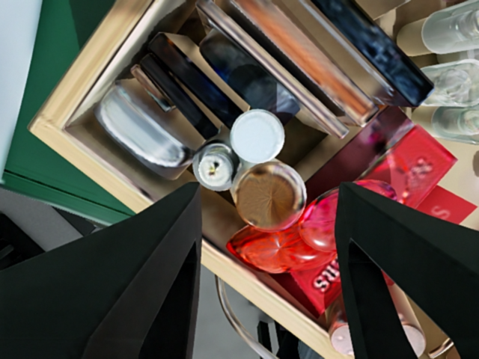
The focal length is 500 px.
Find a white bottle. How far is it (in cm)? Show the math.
Pixel: (251, 140)
Endpoints: (229, 136), (284, 136)
Apparent size = 284 − 229 = 55 px
True size ≈ 1.7 cm
Depth = focal length × true size ÷ apparent size = 500 × 1.7 ÷ 55 = 15.5 cm
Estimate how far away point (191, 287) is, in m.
0.099
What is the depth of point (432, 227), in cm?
7.2
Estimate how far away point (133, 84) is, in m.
0.208
